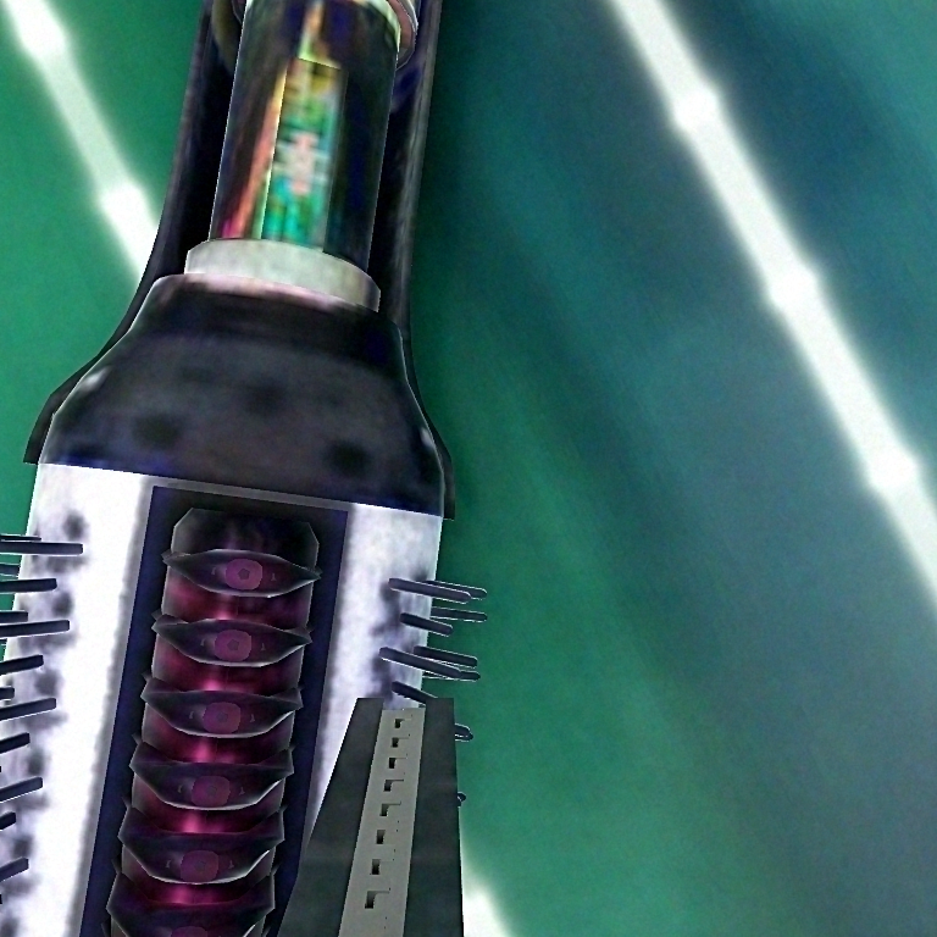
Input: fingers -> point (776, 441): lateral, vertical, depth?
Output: 7.5 centimetres to the right, then 2.5 centimetres up, then 7.4 centimetres forward.
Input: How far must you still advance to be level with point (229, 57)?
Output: 7.6 centimetres.
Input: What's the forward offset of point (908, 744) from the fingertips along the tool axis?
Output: 5.4 centimetres.
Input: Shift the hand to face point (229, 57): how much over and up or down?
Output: 3.8 centimetres to the left, then 10.0 centimetres up.
